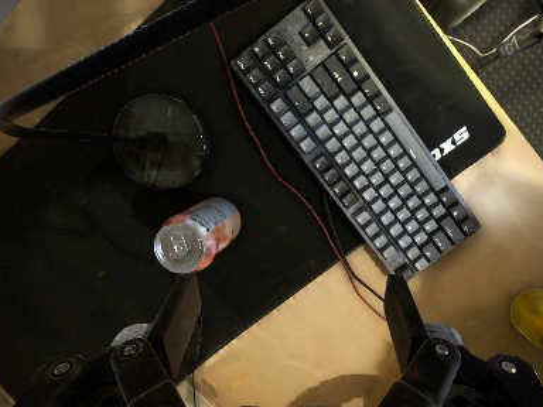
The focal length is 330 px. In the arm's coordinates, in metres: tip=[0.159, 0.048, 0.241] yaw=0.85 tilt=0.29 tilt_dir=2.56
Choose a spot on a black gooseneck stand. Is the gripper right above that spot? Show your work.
Black gooseneck stand: at (146, 133)
Spot straight below the gripper: (309, 190)
Offset right in the image: about -0.206 m
Offset up in the image: about 0.074 m
Image right, in the arm's axes = (cos(yaw), sin(yaw)) = (cos(0.85), sin(0.85)) = (0.660, 0.751)
Image up, in the arm's axes = (-sin(yaw), cos(yaw)) = (-0.751, 0.660)
Move = offset right * image right + offset up * image up = -0.206 * (0.660, 0.751) + 0.074 * (-0.751, 0.660) = (-0.192, -0.106) m
Target = tip + move = (0.159, 0.048) + (-0.192, -0.106) = (-0.033, -0.058) m
Length of the move = sqrt((-0.192)^2 + (-0.106)^2) = 0.219 m
Lined up (within 0.02 m)? 0.219 >= 0.02, so no
